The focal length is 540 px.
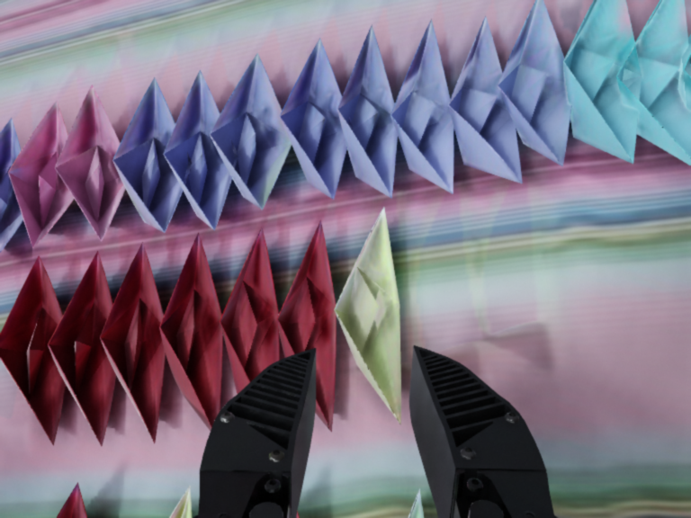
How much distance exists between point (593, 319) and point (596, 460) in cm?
5.6

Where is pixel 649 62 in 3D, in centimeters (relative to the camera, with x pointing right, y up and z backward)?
(13.3, 8.6, -23.7)

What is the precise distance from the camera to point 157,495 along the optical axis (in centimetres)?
25.1

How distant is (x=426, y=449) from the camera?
6.52 inches

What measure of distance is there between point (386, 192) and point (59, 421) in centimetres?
19.8

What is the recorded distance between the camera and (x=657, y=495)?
0.206 meters

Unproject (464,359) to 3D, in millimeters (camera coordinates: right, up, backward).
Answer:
(52, -44, -237)

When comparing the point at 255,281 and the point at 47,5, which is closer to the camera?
the point at 255,281

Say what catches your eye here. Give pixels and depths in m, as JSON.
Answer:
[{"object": "dark red paper boat", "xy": [200, 361], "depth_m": 0.259}, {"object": "lavender paper boat", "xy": [477, 129], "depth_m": 0.246}, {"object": "pale green paper boat", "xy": [364, 317], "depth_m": 0.237}, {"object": "pink paper boat", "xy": [101, 184], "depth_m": 0.286}]

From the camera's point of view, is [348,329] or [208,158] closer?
[348,329]

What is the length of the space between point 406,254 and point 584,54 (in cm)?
12.1

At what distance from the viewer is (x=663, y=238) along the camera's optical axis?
9.00 inches

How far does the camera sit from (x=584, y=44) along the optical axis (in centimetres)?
25.1

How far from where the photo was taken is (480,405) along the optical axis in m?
0.158

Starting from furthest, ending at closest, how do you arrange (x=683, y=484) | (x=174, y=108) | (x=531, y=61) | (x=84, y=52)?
(x=84, y=52) > (x=174, y=108) > (x=531, y=61) > (x=683, y=484)

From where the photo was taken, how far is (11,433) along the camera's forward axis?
10.84 inches

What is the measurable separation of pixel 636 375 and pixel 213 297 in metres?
0.188

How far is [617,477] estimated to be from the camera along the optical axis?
21.1 centimetres
